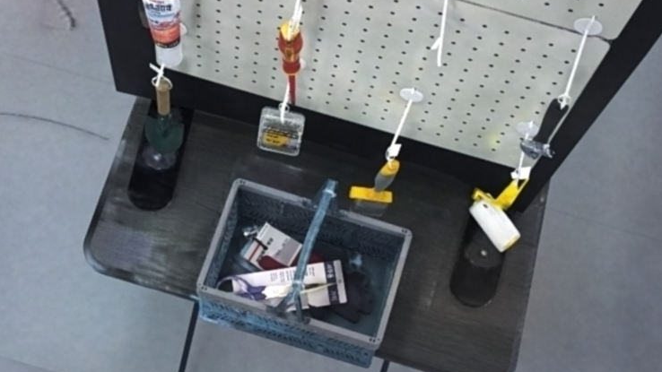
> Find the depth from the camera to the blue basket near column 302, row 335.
~6.2 ft
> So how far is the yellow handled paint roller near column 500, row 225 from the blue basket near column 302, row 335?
~1.2 ft
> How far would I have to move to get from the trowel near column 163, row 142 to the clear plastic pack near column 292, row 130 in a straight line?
~0.8 ft
